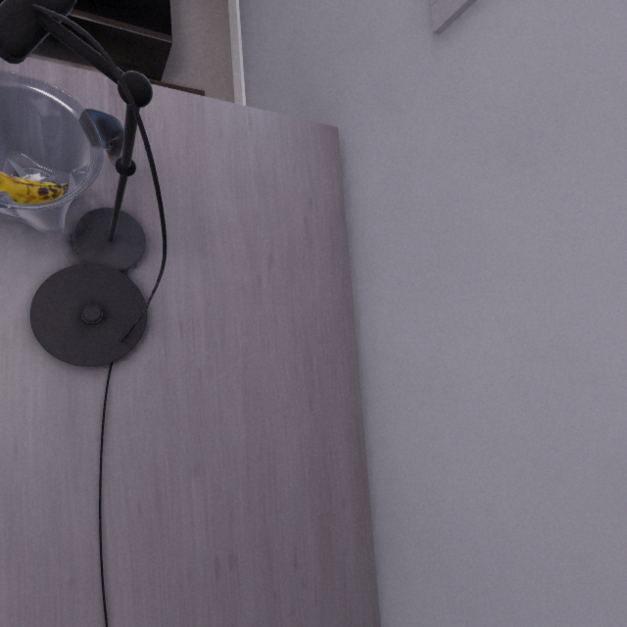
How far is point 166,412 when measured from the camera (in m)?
0.774

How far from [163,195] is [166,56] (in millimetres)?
926

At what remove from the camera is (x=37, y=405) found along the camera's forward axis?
0.682 metres

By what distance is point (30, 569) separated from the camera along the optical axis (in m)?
0.655

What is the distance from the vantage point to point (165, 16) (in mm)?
1370

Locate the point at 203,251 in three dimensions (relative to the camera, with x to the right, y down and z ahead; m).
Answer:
(-0.220, -0.124, 0.839)

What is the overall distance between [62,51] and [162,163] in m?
0.966

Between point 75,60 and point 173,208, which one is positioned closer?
point 173,208

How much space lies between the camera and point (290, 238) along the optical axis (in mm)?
935

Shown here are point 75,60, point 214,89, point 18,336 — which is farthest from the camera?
point 214,89

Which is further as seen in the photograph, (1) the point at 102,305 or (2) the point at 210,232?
(2) the point at 210,232

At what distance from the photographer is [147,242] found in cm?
79.0

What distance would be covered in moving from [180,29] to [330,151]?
3.632ft

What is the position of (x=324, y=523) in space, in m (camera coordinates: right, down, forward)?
(0.024, 0.451, 0.901)

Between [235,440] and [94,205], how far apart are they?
0.510m

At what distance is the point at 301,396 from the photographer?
2.975 feet

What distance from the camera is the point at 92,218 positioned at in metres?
0.734

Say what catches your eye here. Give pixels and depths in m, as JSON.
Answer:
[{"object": "black disc", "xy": [95, 314], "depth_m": 0.697}]
